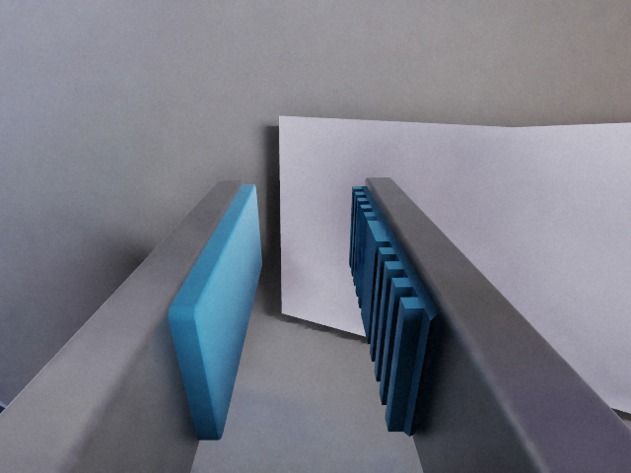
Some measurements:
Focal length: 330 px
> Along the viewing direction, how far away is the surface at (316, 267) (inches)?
Close to 4 inches.
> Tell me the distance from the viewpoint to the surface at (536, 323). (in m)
0.10 metres, roughly.
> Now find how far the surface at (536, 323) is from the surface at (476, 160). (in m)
My estimate is 0.05 metres.
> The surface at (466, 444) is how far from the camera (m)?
Its depth is about 0.03 metres.
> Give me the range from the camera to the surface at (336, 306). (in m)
The depth is 0.10 metres.
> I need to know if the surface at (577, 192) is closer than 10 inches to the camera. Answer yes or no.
yes
